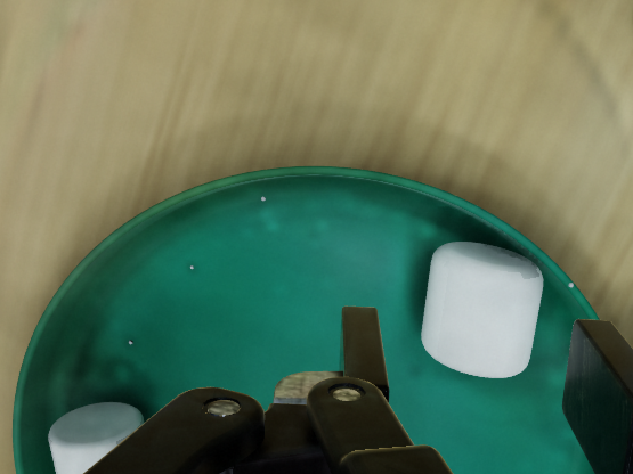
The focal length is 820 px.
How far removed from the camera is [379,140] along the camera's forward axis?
234 mm

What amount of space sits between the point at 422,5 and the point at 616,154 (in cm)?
6.9

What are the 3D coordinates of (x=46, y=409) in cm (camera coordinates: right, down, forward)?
(-8.5, 5.4, 25.6)

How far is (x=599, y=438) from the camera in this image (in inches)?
5.78

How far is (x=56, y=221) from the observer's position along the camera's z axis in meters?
0.25

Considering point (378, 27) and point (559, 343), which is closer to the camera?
point (378, 27)

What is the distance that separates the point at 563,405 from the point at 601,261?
0.08 metres

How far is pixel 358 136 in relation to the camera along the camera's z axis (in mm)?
234

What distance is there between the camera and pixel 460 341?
0.727 feet

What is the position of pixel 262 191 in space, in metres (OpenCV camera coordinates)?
(-0.016, -0.013, 0.236)

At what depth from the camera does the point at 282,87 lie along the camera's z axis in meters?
0.23

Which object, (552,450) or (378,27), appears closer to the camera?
(378,27)

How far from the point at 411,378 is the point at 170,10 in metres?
0.13

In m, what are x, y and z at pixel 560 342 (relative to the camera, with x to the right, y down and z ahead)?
(0.073, 0.032, 0.246)

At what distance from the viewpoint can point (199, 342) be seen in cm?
25.2

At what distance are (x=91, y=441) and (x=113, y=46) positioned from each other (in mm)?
114

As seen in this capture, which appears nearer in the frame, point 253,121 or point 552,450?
point 253,121

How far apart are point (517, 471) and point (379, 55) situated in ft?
0.45

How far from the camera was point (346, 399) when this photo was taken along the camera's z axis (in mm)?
122

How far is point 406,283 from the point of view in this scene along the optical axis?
24.3 centimetres
